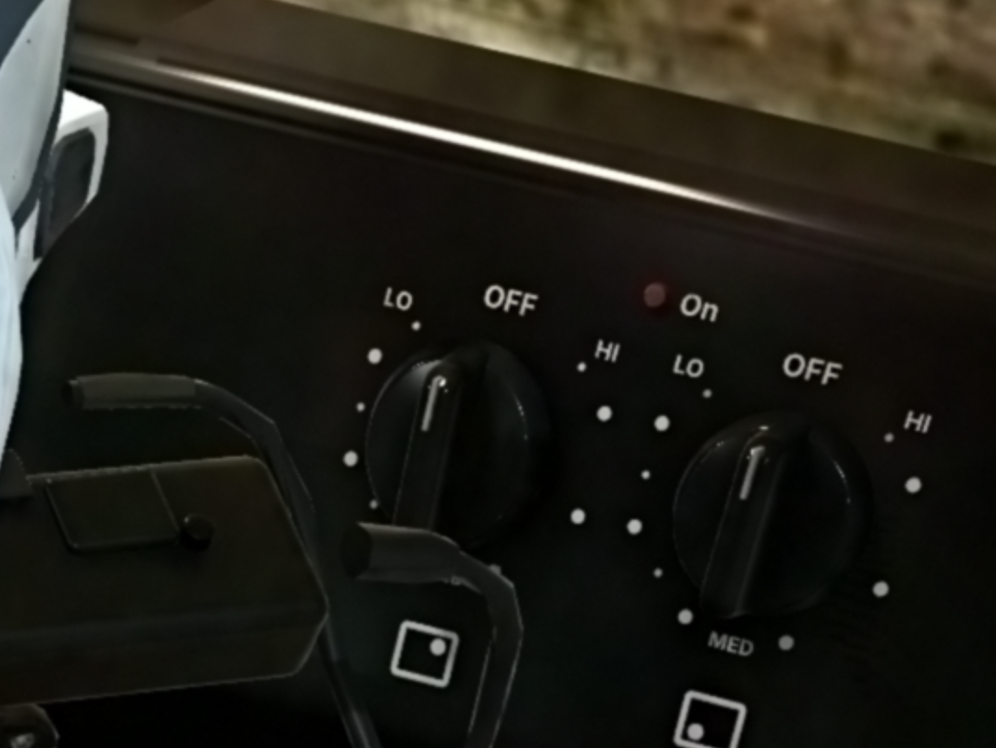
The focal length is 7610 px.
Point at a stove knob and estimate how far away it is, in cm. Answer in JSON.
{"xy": [798, 496], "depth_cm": 172.8}
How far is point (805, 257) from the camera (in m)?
1.73
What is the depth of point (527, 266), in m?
1.76
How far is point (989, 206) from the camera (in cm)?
174.1
